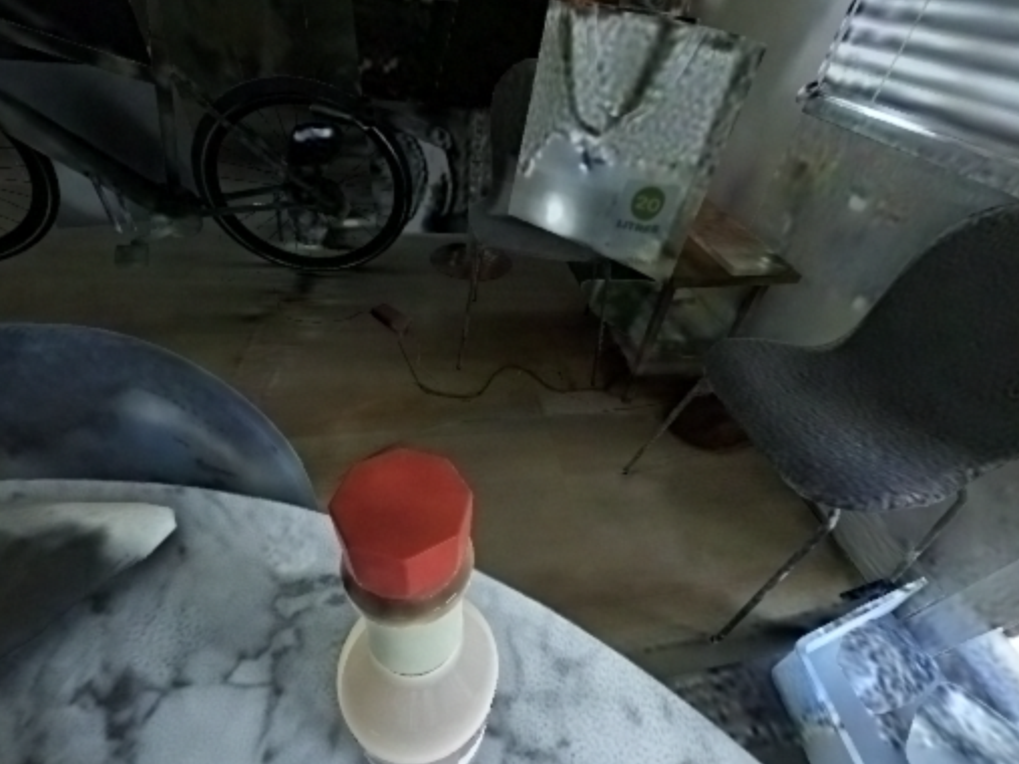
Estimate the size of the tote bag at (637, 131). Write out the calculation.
Real size ≈ 47.0 cm
Edge pixels: (532, 88), (717, 165)
Size in pixels = sqrt((717 - 532)^2 + (165 - 88)^2) = 200 px
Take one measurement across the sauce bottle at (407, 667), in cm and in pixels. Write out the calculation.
Real size ≈ 4.6 cm
Edge pixels: (338, 667), (498, 667)
Size in pixels = 498 - 338 = 160 px
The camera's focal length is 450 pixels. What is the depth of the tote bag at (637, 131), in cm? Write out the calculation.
Depth = focal length * real size / size in pixels = 450 * 47.0 / 200 = 105.8 cm
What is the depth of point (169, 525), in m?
0.25
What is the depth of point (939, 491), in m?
0.76
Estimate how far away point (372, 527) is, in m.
0.07
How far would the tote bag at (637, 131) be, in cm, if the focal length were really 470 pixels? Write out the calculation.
Depth = focal length * real size / size in pixels = 470 * 47.0 / 200 = 110.5 cm
